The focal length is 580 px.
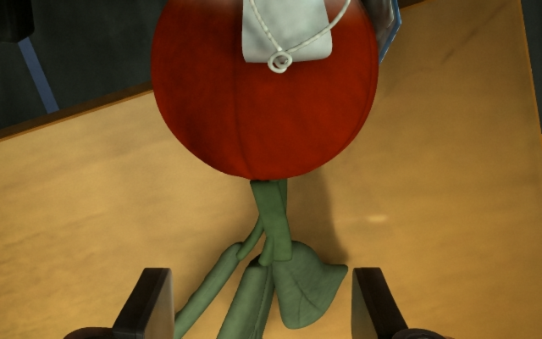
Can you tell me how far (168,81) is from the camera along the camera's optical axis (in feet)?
0.582

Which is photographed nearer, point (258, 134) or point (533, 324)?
point (258, 134)

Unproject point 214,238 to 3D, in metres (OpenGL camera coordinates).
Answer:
(-0.027, -0.033, -0.273)

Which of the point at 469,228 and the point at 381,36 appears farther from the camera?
the point at 469,228

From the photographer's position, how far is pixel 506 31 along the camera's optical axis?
234 millimetres

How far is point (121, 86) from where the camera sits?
1.152 m

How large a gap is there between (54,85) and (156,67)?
1056 mm

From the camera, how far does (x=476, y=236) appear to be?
27.1 centimetres

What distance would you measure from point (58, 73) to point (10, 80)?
9.9cm

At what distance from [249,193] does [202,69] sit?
10.5cm

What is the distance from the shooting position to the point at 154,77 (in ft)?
0.612

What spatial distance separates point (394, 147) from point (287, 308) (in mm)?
85

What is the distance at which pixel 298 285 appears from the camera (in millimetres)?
236

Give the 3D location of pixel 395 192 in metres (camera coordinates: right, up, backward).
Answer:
(0.057, -0.011, -0.262)

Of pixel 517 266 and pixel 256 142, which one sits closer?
pixel 256 142

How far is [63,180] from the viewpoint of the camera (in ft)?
0.858

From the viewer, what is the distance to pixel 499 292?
0.283 m
